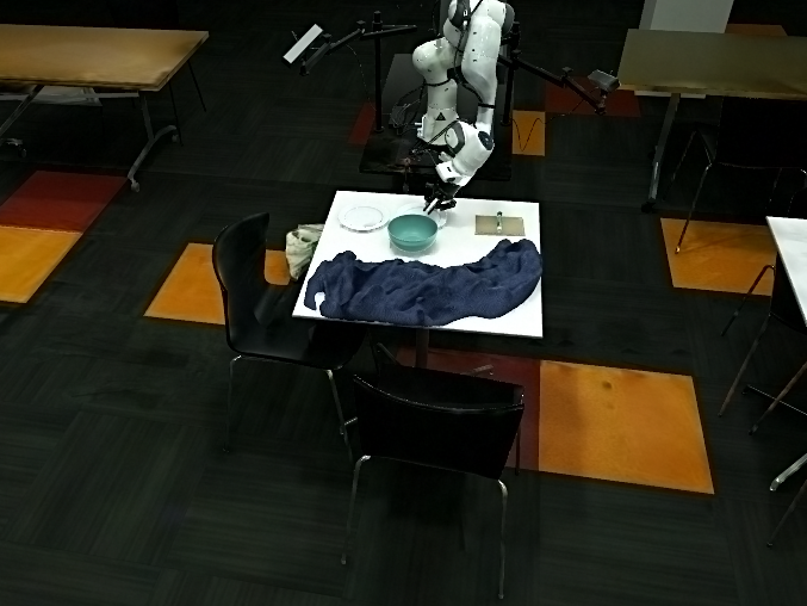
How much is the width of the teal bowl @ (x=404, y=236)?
Approximately 0.17 m.
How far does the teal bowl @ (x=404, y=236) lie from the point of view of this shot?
2.59 m or so.
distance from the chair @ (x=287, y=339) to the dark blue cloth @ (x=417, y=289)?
I get 0.59 m.
